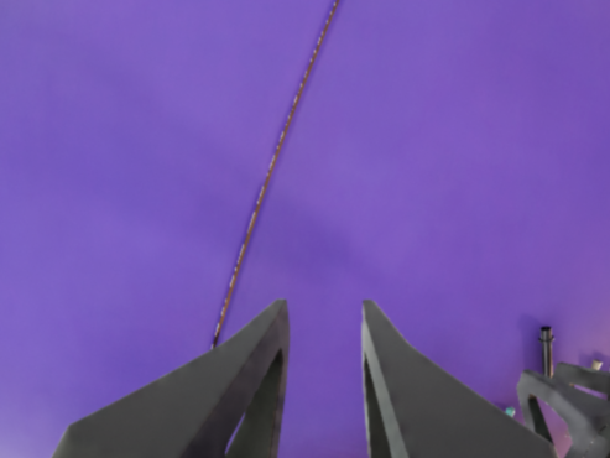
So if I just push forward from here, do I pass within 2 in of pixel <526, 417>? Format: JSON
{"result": false}
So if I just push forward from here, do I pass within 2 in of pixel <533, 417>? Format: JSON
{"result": false}
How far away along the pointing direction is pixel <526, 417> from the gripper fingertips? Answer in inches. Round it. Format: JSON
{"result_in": 1}
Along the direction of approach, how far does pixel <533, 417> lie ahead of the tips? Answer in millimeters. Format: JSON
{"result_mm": 18}
